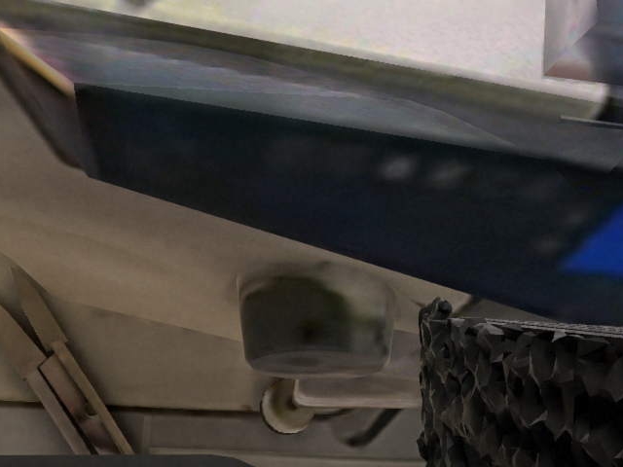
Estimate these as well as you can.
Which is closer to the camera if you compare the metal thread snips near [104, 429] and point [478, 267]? point [478, 267]
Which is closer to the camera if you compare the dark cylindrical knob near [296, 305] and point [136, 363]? dark cylindrical knob near [296, 305]
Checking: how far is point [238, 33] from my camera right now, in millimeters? 156
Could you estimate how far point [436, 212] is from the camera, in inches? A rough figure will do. 8
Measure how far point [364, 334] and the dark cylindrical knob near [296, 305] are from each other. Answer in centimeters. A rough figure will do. 2
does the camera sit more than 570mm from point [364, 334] no
